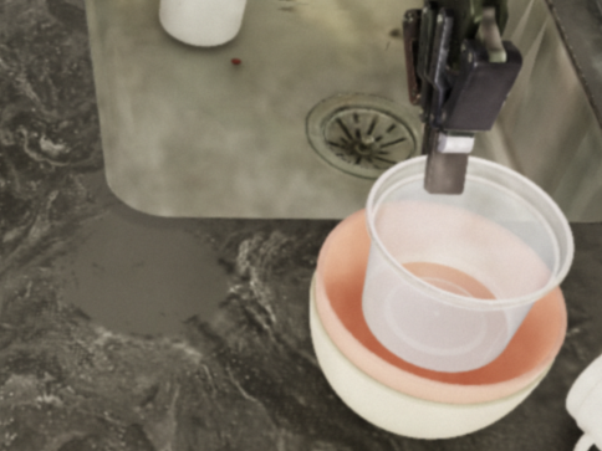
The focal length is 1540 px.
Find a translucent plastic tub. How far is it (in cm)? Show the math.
Pixel: (437, 249)
Edges: (368, 261), (569, 267)
Apparent span = √((569 − 368)² + (267 − 261)²) = 201 px
Physical span ≈ 11.0 cm
Depth = focal length × physical span / apparent span = 1540 × 11.0 / 201 = 84.3 cm
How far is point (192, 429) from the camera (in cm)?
92.5
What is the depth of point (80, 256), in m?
1.01
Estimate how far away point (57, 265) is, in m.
1.00
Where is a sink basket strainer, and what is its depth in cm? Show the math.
Pixel: (362, 148)
Edges: (324, 124), (411, 153)
Apparent span = √((411 − 324)² + (153 − 124)²) = 92 px
Physical span ≈ 8.1 cm
Depth = focal length × physical span / apparent span = 1540 × 8.1 / 92 = 135.6 cm
